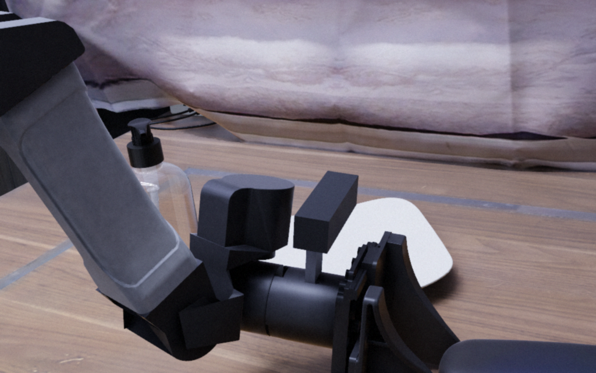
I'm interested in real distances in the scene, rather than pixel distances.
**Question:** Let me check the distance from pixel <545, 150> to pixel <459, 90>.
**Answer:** 12.3 centimeters

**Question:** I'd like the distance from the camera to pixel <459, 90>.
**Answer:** 103.4 centimeters

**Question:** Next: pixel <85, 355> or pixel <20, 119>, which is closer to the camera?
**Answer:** Pixel <20, 119>

